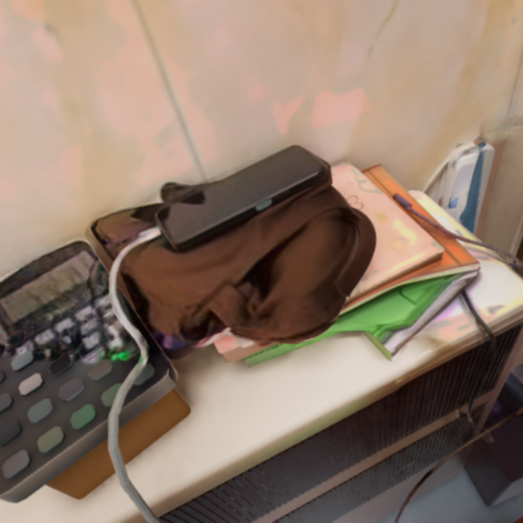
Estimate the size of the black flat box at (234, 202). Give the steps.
Physical span ≈ 17.0 cm
Edge pixels: (167, 236), (323, 159)
Span in the image = √((323 − 167)² + (236 − 159)²) = 174 px
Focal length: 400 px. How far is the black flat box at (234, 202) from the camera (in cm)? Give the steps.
Distance from the camera = focal length × physical span / span in the image = 400 × 17.0 / 174 = 39.1 cm
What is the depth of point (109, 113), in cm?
36.4
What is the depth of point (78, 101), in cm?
34.9
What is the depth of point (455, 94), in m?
0.483
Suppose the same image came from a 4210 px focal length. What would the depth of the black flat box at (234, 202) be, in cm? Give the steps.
Distance from the camera = focal length × physical span / span in the image = 4210 × 17.0 / 174 = 411.3 cm
